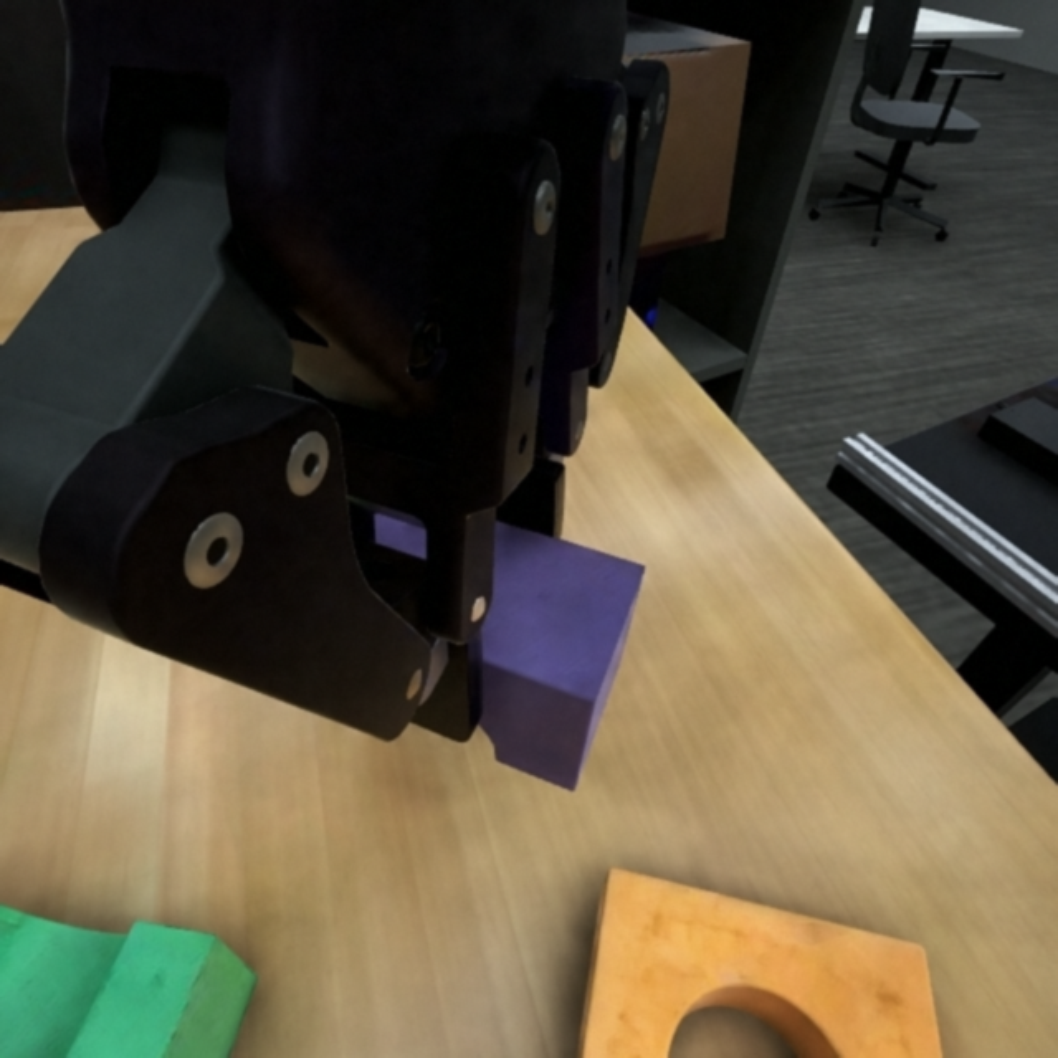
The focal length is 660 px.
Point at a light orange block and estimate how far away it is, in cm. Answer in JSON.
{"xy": [827, 992], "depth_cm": 14.7}
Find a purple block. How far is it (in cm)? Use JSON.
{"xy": [567, 642], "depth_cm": 12.6}
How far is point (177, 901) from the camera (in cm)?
17.4
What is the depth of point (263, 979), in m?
0.163
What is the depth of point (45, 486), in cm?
3.9
